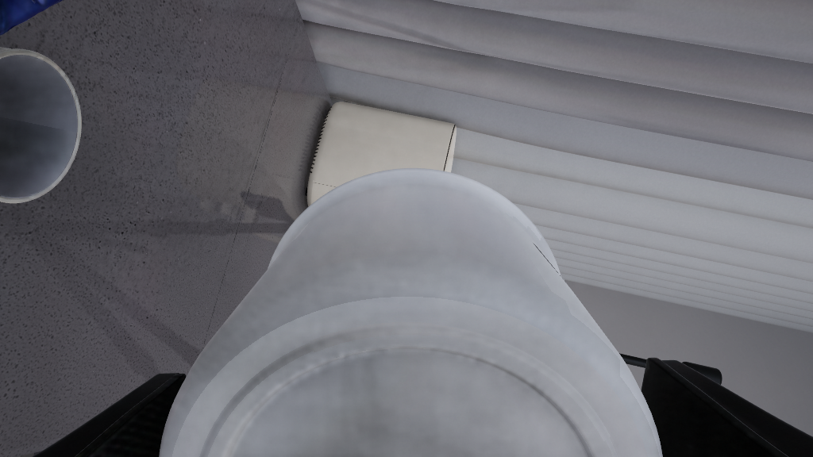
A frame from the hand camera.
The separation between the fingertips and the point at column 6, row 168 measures 0.32m.
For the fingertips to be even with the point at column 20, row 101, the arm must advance 0.23m.
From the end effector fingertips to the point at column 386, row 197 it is 0.05m.
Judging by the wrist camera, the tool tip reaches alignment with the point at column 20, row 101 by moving up.
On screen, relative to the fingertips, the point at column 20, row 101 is higher.
